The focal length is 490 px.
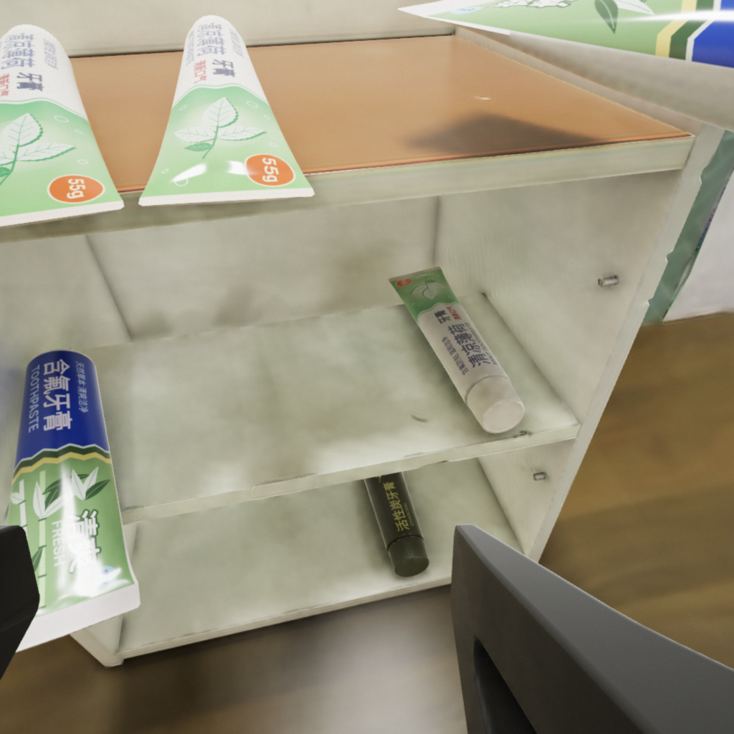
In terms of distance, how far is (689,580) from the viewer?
0.374m

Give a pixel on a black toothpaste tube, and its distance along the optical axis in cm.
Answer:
[403, 517], 37.2 cm

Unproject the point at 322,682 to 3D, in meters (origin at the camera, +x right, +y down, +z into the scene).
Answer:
(-0.030, 0.213, 0.328)

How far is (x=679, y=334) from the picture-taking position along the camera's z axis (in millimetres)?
601

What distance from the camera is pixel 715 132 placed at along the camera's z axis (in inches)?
6.72

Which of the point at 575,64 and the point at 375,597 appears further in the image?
the point at 375,597

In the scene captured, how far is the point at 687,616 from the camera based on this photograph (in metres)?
0.354

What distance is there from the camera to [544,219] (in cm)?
27.5

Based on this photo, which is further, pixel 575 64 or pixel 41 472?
pixel 41 472

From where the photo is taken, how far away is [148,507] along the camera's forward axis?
23.9 centimetres

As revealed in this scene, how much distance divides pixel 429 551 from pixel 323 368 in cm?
17.8

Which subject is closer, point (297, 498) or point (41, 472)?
point (41, 472)

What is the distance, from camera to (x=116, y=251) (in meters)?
0.408

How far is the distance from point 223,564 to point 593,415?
289 millimetres

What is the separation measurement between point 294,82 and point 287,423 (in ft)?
0.590

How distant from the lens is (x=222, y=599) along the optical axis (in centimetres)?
35.7

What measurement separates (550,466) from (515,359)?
0.240 ft

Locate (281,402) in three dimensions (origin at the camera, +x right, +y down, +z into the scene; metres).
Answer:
(-0.051, 0.021, 0.290)
